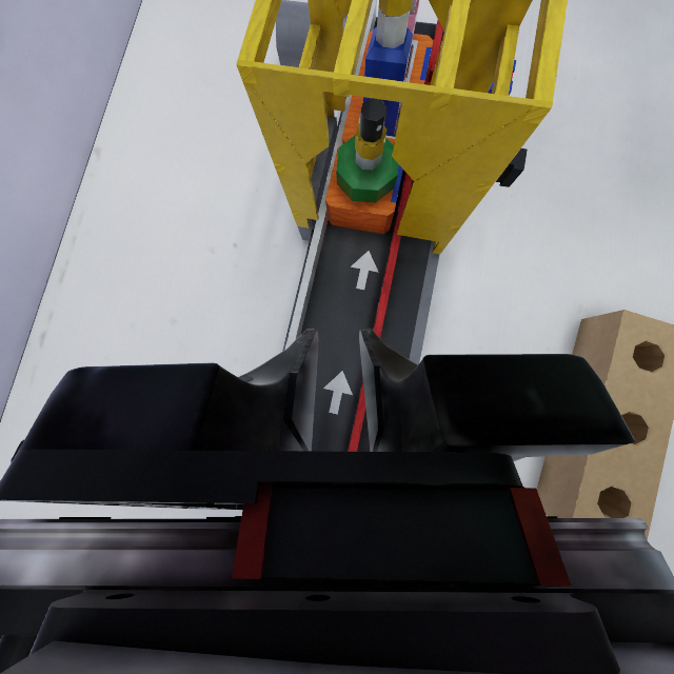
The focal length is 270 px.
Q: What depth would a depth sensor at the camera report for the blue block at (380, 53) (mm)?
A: 192 millimetres
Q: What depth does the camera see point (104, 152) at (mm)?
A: 331 millimetres
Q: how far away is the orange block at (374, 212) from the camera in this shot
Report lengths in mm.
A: 236 millimetres
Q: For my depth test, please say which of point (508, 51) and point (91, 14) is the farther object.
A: Point (91, 14)
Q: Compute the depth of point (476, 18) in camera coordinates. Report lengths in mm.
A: 175 millimetres
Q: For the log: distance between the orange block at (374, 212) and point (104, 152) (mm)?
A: 351 millimetres
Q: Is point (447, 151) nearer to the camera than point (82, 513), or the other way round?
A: Point (447, 151)
